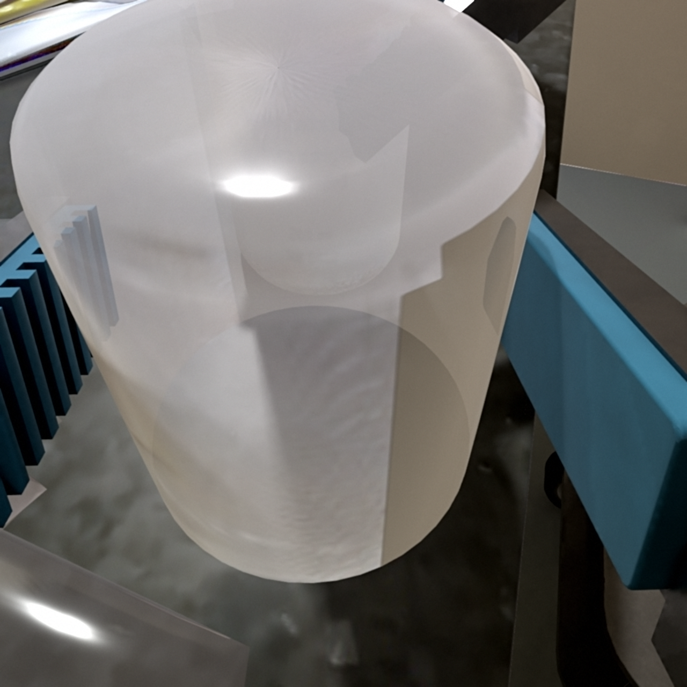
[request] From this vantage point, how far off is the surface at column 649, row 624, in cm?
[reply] 51.9 cm
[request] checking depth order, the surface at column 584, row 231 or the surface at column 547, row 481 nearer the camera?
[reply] the surface at column 584, row 231
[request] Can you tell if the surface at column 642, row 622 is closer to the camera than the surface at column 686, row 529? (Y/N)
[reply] N
